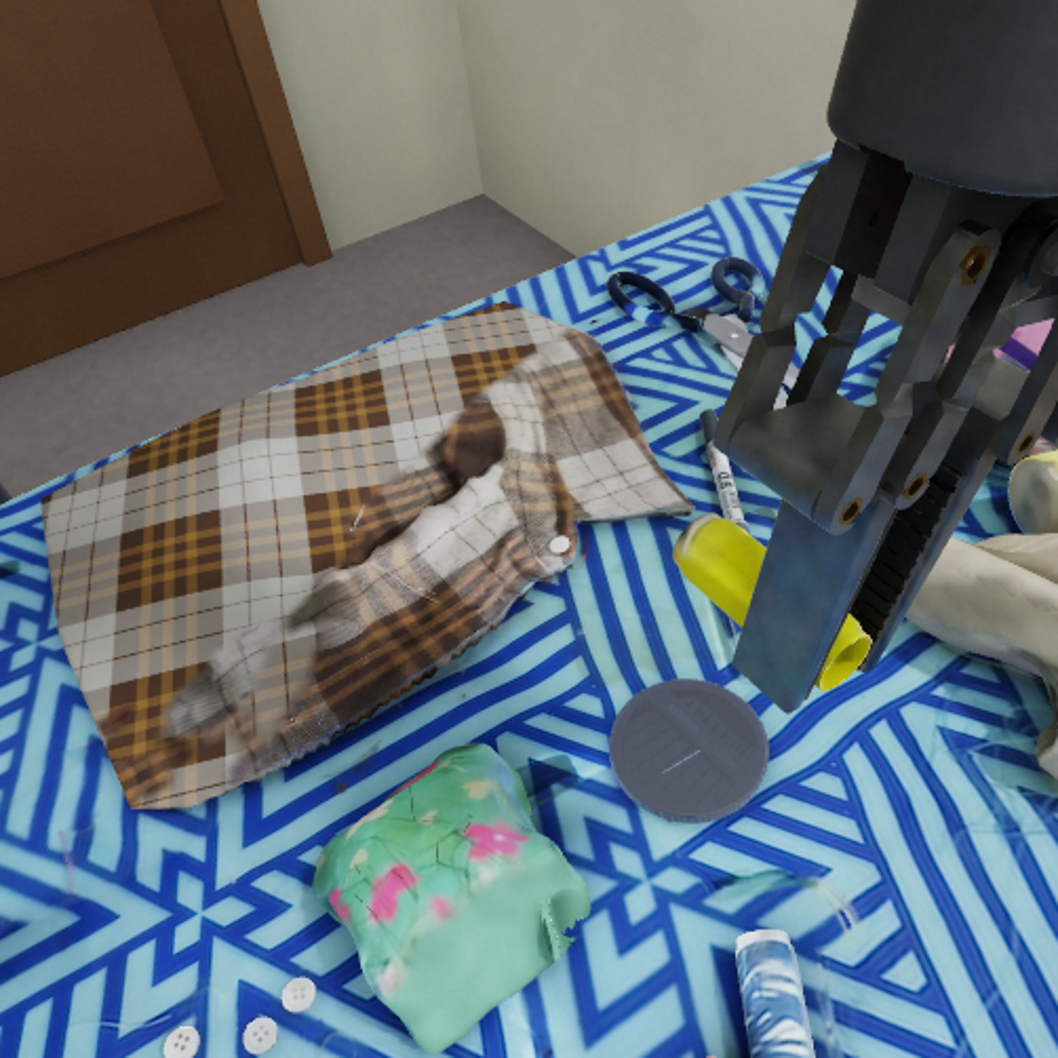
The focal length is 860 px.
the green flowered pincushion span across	7.4 centimeters
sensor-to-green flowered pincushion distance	28.2 centimeters
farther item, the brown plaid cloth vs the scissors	the scissors
